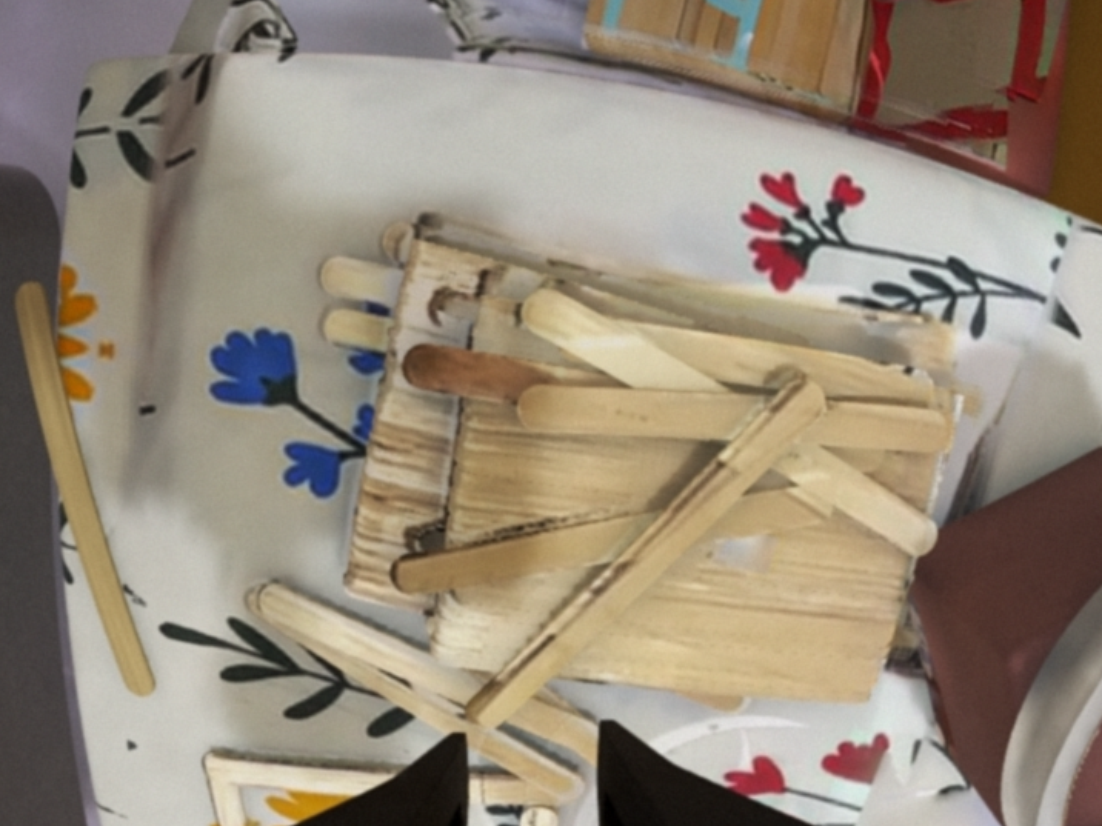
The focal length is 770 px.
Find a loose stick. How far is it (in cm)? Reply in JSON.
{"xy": [570, 328], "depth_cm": 16.3}
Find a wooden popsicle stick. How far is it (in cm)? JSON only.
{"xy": [94, 552], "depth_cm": 21.3}
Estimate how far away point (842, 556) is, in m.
0.182
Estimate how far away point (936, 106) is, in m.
0.333
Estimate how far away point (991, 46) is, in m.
0.319
